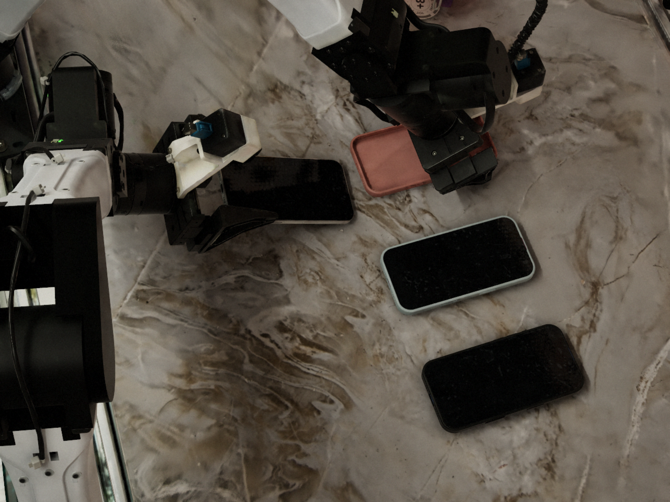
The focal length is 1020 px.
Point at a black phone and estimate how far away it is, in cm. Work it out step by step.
Pixel: (476, 376)
Endpoints: (434, 398), (571, 354)
Apparent span = sqrt((571 - 434)**2 + (398 - 354)**2) = 144 px
Physical span ~ 14.5 cm
Distance from the camera = focal length * physical span / apparent span = 1020 * 14.5 / 144 = 102.7 cm
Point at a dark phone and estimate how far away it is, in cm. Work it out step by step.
Pixel: (423, 273)
Endpoints: (391, 282), (524, 243)
Apparent span = sqrt((524 - 391)**2 + (282 - 243)**2) = 139 px
Physical span ~ 14.5 cm
Distance from the camera = focal length * physical span / apparent span = 1020 * 14.5 / 139 = 106.4 cm
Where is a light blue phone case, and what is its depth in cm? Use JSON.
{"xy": [489, 289], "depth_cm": 103.1}
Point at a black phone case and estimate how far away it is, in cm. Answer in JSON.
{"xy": [424, 376], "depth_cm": 98.9}
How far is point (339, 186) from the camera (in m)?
1.067
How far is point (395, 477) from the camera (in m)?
0.957
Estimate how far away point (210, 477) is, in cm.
94.5
